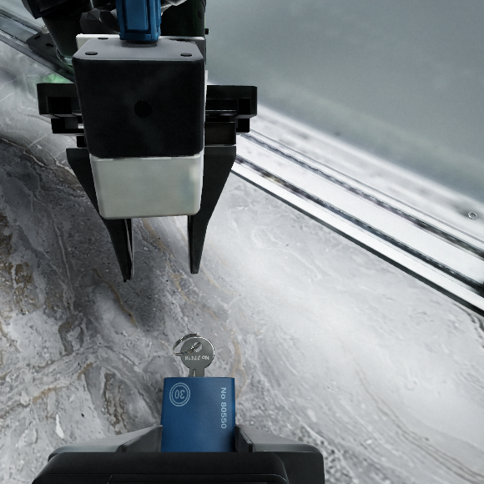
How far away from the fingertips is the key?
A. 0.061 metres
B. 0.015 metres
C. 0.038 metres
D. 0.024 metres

C.

